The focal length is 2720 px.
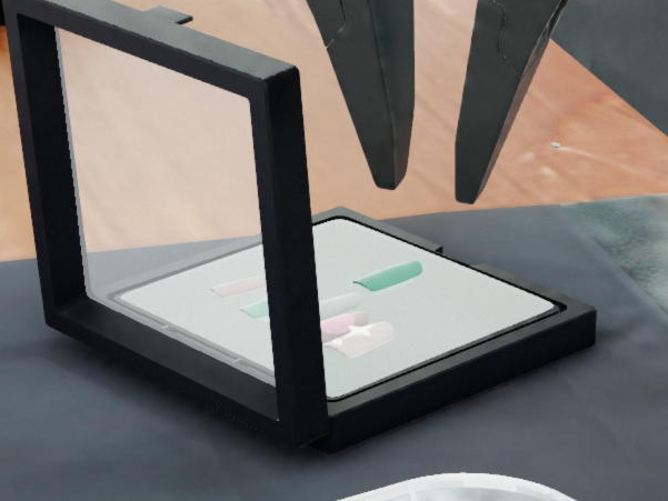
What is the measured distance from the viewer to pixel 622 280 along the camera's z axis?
706 millimetres

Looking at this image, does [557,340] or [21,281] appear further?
[21,281]

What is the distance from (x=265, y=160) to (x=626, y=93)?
44.9cm

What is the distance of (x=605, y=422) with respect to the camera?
0.629m

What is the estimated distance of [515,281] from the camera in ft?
2.229

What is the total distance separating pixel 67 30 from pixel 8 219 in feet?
0.466

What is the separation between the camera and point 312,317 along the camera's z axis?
23.43 inches

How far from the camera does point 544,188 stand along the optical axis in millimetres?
768

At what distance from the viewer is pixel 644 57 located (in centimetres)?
100.4

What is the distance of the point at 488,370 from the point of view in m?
0.642

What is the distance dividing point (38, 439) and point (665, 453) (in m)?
0.142

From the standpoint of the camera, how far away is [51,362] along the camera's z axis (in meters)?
0.660

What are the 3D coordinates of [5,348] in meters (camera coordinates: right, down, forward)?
(-0.081, 0.024, 0.668)

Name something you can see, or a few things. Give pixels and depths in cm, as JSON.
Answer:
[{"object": "pale pink press-on nail", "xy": [375, 336], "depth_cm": 64.5}, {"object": "black display box", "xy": [131, 153], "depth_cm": 62.7}, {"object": "green press-on nail", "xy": [380, 278], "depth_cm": 67.6}]

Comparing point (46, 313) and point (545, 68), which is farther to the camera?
point (545, 68)

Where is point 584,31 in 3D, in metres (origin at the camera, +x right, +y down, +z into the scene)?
(0.091, -0.080, 0.988)

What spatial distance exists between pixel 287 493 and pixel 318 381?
26mm

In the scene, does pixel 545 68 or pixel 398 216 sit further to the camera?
pixel 545 68
